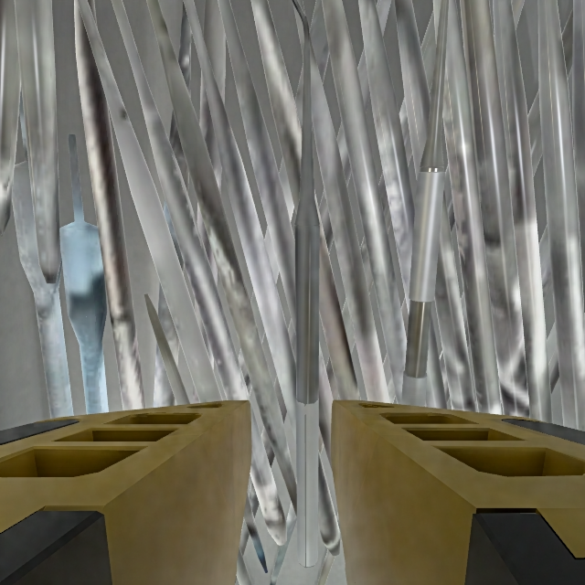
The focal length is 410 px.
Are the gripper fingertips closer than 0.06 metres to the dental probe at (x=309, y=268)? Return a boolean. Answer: True
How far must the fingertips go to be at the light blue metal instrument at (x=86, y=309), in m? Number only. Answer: 0.056
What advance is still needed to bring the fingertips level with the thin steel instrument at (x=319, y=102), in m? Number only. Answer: 0.012
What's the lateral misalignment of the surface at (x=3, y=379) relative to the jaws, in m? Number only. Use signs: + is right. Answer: -0.070
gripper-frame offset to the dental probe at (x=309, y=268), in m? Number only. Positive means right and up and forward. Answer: (0.004, 0.033, 0.008)
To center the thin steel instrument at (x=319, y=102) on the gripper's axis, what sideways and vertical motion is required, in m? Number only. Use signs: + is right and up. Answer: (0.006, 0.067)
